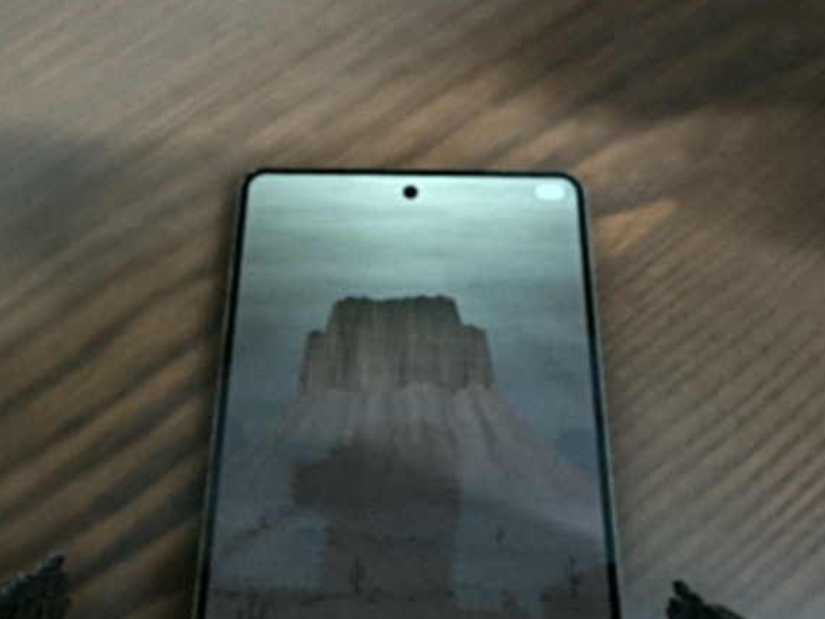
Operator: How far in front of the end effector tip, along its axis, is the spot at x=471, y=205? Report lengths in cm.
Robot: ~5.1 centimetres
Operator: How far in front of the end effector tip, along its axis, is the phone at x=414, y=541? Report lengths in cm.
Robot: ~1.2 centimetres
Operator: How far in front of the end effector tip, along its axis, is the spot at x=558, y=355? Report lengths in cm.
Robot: ~3.2 centimetres
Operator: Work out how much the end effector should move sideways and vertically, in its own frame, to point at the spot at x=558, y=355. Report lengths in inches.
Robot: 1.5 inches to the right; 1.2 inches up
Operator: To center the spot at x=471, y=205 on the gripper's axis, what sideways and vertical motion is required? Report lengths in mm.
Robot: 22 millimetres to the right; 58 millimetres up
